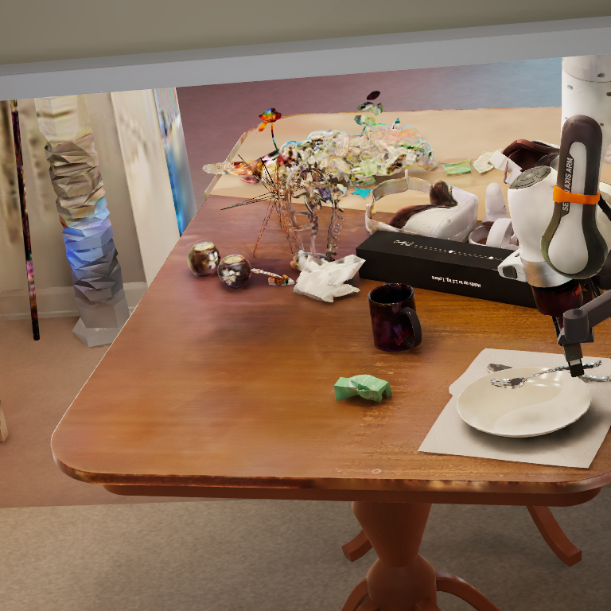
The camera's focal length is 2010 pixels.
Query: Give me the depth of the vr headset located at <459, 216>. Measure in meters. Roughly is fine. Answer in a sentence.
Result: That's 3.8 meters.
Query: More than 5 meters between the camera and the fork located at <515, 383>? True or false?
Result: False
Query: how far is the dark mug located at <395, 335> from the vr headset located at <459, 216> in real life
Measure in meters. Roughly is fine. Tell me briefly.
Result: Roughly 0.4 meters.
